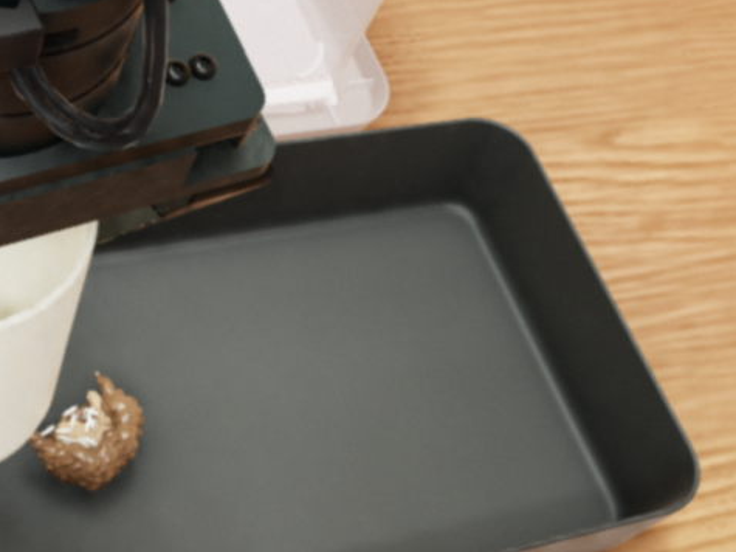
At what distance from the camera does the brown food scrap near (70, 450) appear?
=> 43.5 cm
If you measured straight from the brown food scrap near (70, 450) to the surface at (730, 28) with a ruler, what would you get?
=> 42.6 cm
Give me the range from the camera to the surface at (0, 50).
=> 20.2 cm
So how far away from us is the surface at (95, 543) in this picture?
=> 44.3 cm
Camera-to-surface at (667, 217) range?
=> 60.5 cm
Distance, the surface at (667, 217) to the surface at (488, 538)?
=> 19.4 cm
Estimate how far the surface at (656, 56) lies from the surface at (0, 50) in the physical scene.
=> 51.2 cm
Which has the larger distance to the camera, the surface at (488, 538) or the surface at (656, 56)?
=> the surface at (656, 56)
